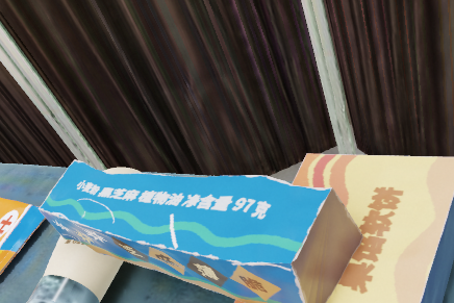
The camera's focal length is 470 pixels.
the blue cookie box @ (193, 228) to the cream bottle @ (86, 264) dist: 0.122 metres.
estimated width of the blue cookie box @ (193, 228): 0.067 metres.
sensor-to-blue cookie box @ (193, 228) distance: 0.255 metres.
